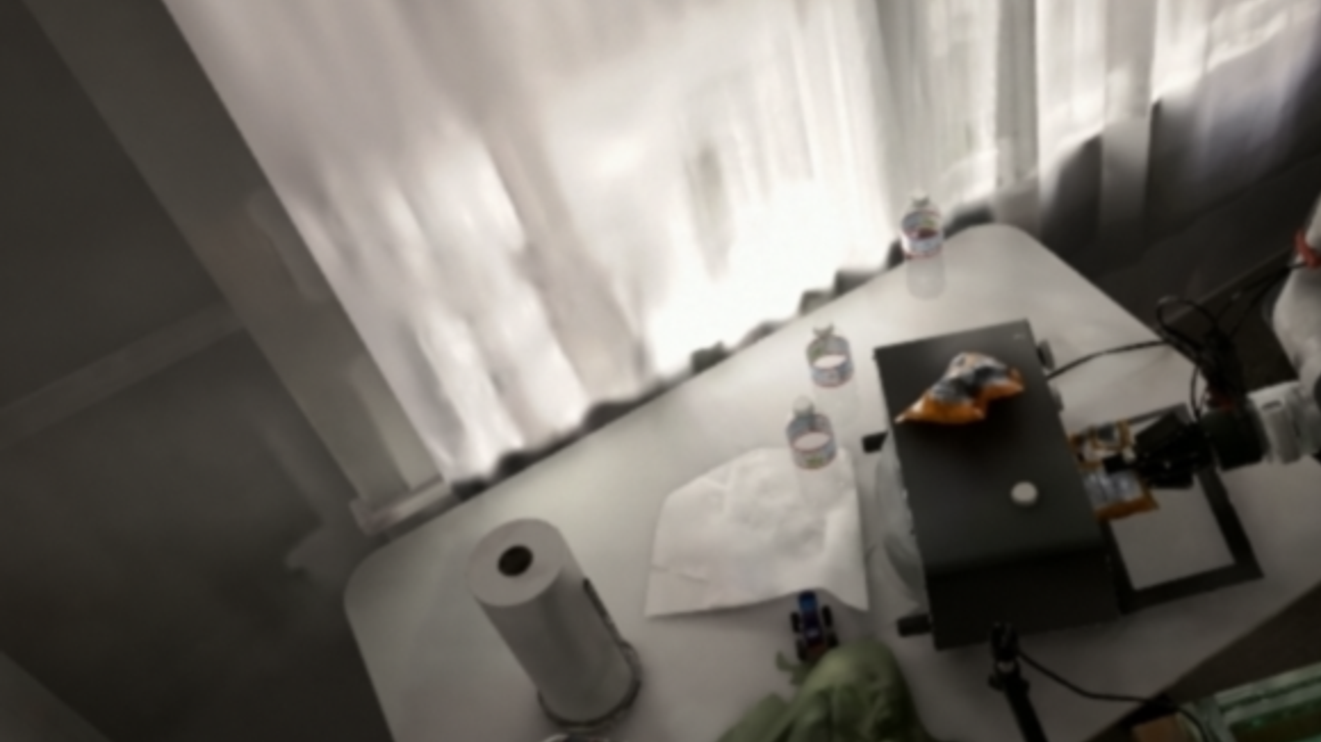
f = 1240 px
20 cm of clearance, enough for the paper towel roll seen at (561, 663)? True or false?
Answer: True
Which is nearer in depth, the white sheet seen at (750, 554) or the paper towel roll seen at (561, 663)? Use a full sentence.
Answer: Of the white sheet seen at (750, 554) and the paper towel roll seen at (561, 663), the lower depth value goes to the paper towel roll.
